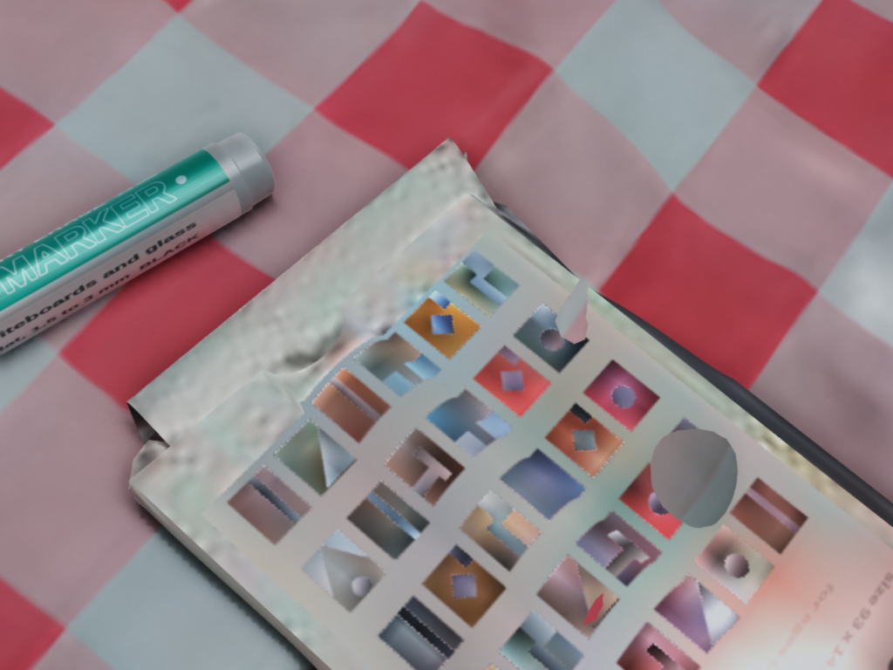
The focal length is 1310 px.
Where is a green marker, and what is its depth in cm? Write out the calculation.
Position in the image: (220, 189)
Opposite edges: (102, 203), (142, 272)
Span in the image = √((142 − 102)² + (272 − 203)²) = 80 px
Real span ≈ 1.6 cm
Depth = focal length × real span ÷ span in the image = 1310 × 1.6 ÷ 80 = 26.2 cm
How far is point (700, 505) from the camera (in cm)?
25.6
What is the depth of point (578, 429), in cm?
26.2
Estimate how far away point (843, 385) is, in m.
0.288
